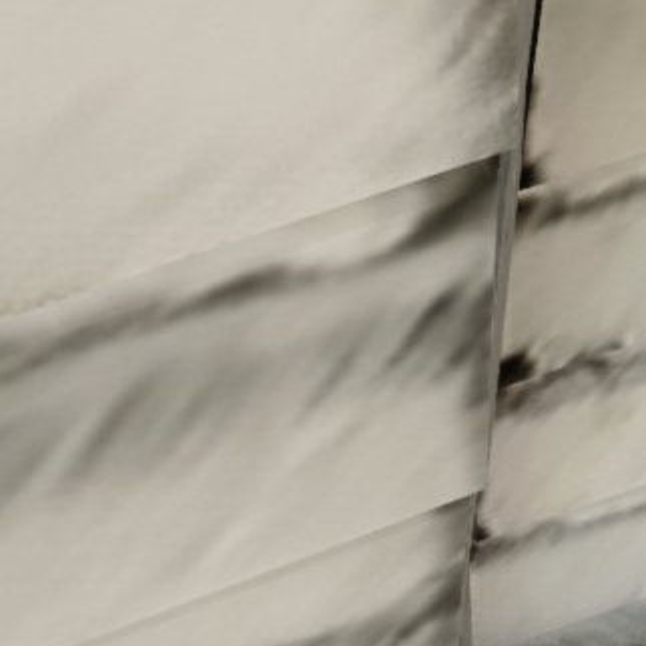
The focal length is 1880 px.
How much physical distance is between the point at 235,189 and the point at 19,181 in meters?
0.022

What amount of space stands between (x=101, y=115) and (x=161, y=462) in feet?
0.199

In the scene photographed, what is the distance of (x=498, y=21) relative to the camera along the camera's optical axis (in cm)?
18.0

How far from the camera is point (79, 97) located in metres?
0.168

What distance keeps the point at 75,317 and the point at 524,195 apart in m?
0.207

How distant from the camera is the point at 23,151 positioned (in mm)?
170

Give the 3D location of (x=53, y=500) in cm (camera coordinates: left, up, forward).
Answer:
(3.1, -2.0, 21.7)

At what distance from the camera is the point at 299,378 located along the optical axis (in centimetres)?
21.7

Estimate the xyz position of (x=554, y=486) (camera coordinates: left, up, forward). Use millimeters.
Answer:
(-61, -43, 495)

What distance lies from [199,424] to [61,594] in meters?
0.033

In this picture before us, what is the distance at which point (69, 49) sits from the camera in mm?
163

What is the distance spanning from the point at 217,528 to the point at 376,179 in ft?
0.207

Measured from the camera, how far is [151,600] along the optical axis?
0.243 metres

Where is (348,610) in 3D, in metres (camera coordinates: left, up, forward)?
(-0.004, -0.042, 0.273)

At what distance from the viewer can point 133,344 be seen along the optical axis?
20.0 cm

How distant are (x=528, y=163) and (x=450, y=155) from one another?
0.185 metres

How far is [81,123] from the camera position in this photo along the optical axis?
170 mm

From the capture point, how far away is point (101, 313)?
0.639 ft
